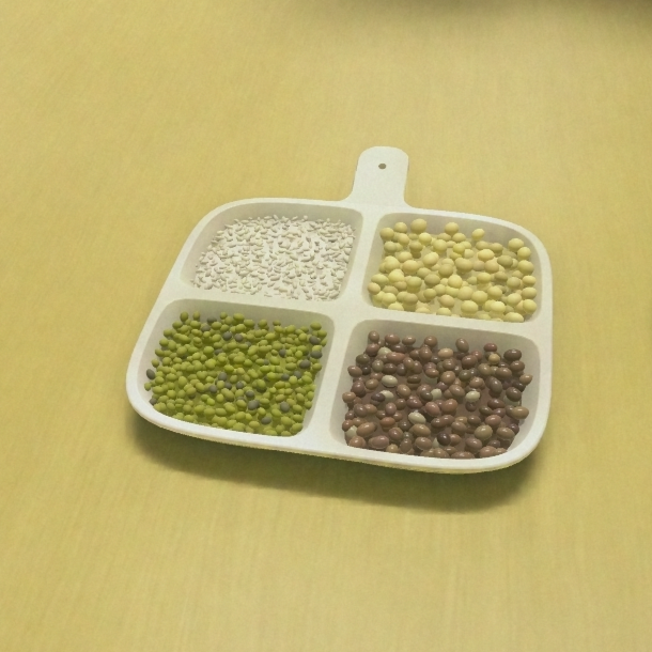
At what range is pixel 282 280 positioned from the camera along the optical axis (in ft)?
1.216

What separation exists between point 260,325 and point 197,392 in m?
0.041

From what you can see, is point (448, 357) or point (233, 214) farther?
point (233, 214)

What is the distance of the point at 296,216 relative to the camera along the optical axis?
404 mm

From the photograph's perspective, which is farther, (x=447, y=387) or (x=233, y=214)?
(x=233, y=214)

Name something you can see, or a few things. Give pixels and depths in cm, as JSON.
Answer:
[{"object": "white divided tray", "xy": [342, 315], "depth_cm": 34.4}]

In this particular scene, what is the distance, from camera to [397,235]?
0.390m

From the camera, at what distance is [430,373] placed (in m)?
0.326

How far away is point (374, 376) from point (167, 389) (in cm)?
8.1

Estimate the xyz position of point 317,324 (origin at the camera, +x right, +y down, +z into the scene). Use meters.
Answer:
(-0.003, 0.000, 0.345)

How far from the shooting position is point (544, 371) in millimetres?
319

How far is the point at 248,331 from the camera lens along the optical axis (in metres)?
0.348

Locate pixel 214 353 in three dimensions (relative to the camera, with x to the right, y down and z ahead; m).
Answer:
(-0.046, 0.011, 0.341)

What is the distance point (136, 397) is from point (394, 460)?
10.0cm

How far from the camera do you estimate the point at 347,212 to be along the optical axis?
0.398m

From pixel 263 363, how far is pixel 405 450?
70mm

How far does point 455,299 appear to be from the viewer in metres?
0.362
